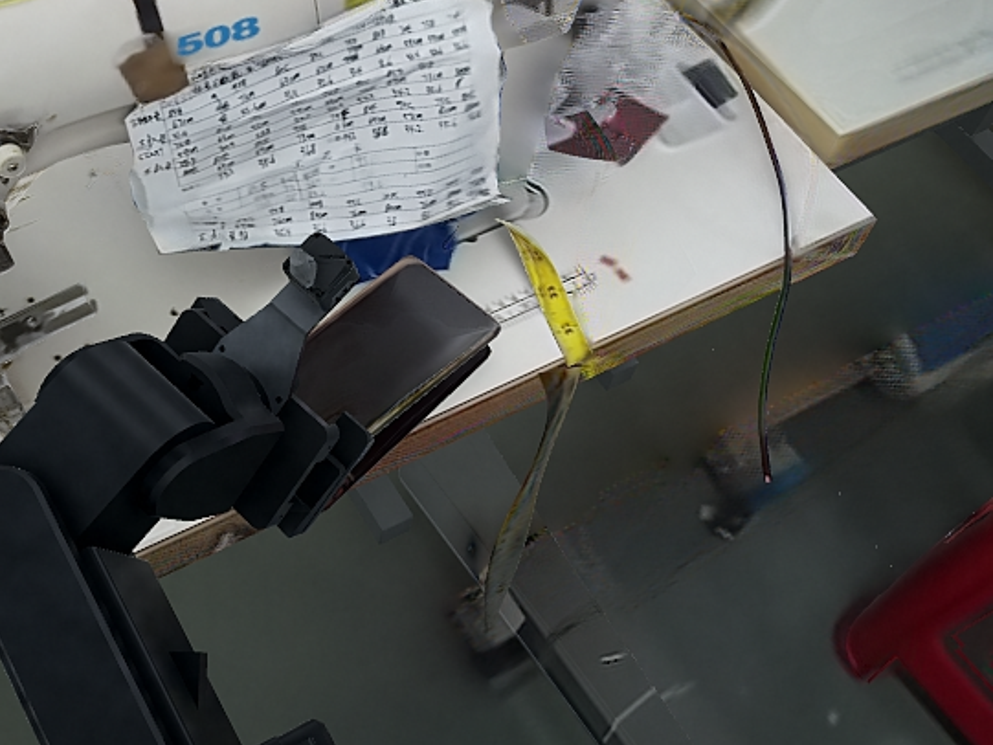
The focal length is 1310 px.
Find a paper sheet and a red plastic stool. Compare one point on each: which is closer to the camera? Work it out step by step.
Paper sheet: at (355, 92), depth: about 72.0 cm
Red plastic stool: at (927, 602), depth: about 142.5 cm
Depths: 72.0 < 142.5
Closer to the camera: paper sheet
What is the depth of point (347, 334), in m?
0.76
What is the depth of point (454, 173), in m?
0.77
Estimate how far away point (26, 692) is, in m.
0.52
